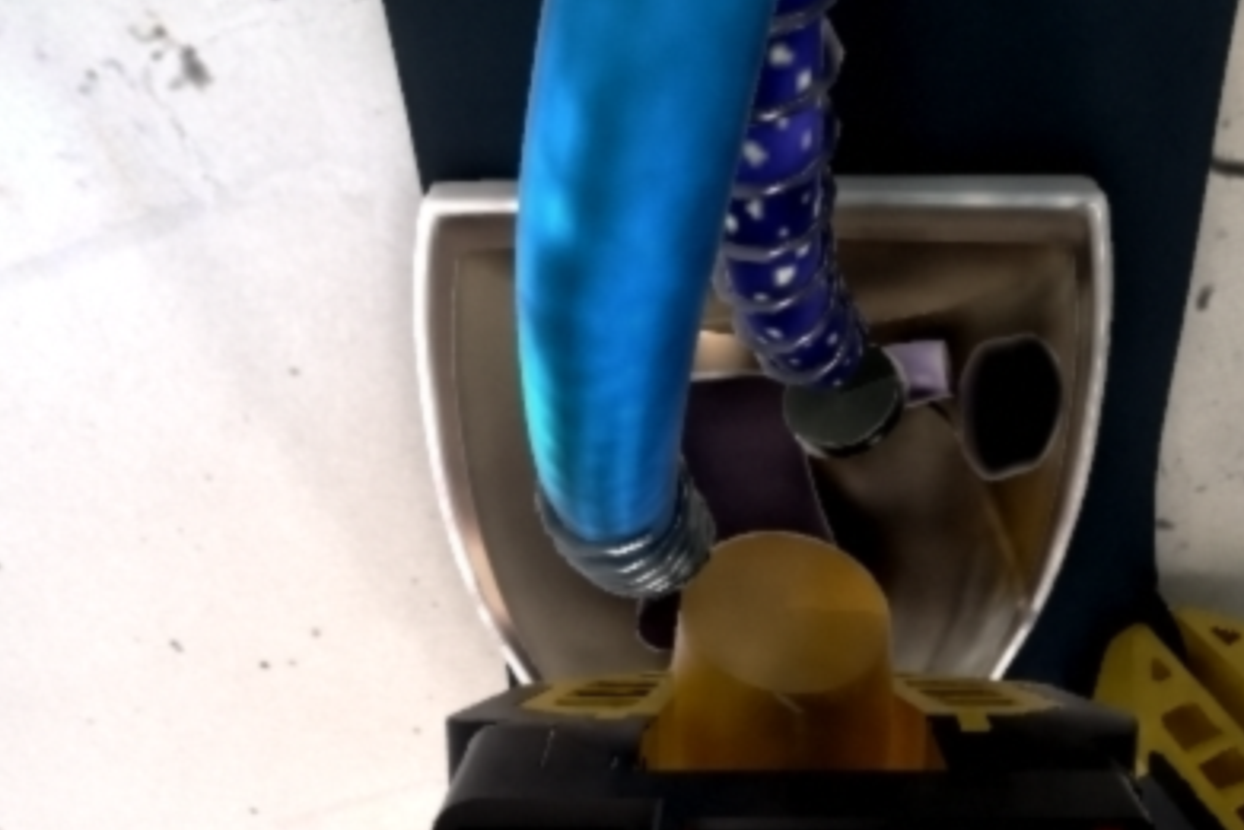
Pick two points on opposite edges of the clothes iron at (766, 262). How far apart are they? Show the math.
Real size ~ 13.5 cm
Edges: (413, 262), (1110, 262)
Apparent size = 1110 - 413 = 697 px
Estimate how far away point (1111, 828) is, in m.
0.11
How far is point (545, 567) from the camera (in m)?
0.23
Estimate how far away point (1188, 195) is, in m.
0.23
